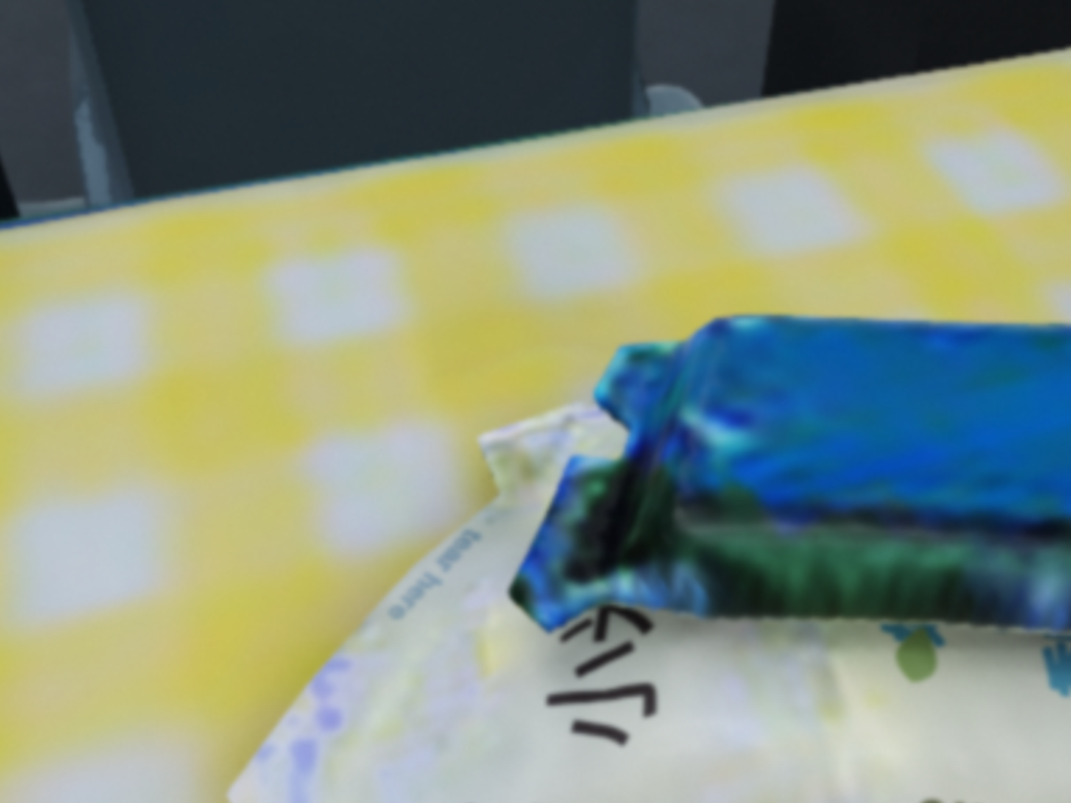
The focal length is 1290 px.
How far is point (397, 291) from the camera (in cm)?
27.9
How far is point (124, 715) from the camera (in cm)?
20.6
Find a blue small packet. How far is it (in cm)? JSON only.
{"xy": [958, 492], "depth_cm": 16.4}
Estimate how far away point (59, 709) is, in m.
0.207
